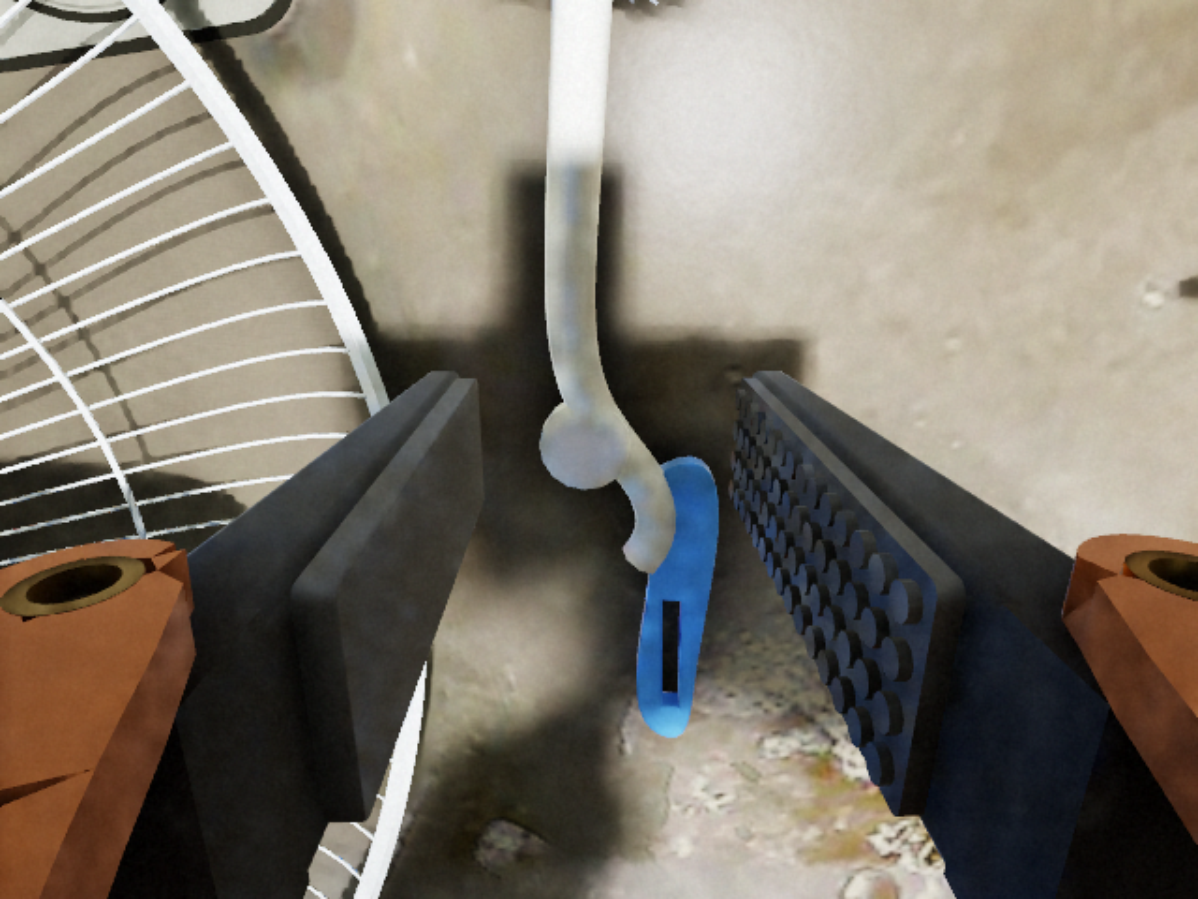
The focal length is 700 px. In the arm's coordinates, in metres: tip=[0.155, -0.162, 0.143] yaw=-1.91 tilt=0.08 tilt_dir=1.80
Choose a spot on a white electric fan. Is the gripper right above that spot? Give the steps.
White electric fan: at (203, 87)
Going straight down, the gripper lands at: (619, 341)
Error right in the picture ≈ -0.079 m
Error up in the picture ≈ 0.054 m
Picture right, in the arm's axes = (cos(yaw), sin(yaw)) = (cos(-1.91), sin(-1.91)) = (-0.333, -0.943)
Picture up, in the arm's axes = (-sin(yaw), cos(yaw)) = (0.943, -0.333)
Move = error right × picture right + error up × picture up = -0.079 × (-0.333, -0.943) + 0.054 × (0.943, -0.333) = (0.077, 0.057) m
New position = tip + move = (0.155, -0.162) + (0.077, 0.057) = (0.232, -0.105) m
Length of the move = √(0.077² + 0.057²) = 0.096 m
Lined up (within 0.02 m)? 0.096 ≥ 0.02, so no
